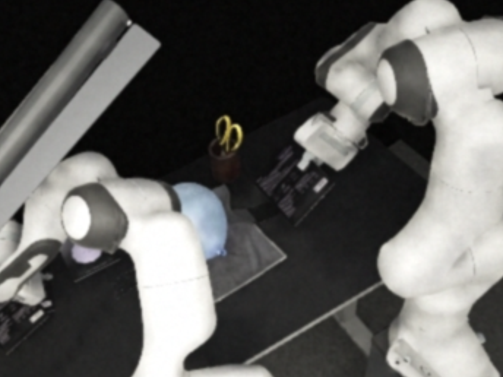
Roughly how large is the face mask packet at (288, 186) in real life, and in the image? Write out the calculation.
Physical size ~ 14.0 cm
Edges: (272, 203), (314, 161)
Apparent size = sqrt((314 - 272)**2 + (203 - 161)**2) = 59 px
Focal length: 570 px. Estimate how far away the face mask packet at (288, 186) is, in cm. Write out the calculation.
Depth = focal length * physical size / apparent size = 570 * 14.0 / 59 = 135.3 cm
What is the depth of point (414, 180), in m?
1.50
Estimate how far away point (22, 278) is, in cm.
110.9
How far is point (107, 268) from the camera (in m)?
1.49
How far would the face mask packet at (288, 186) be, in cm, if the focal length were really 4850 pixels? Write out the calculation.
Depth = focal length * physical size / apparent size = 4850 * 14.0 / 59 = 1150.8 cm
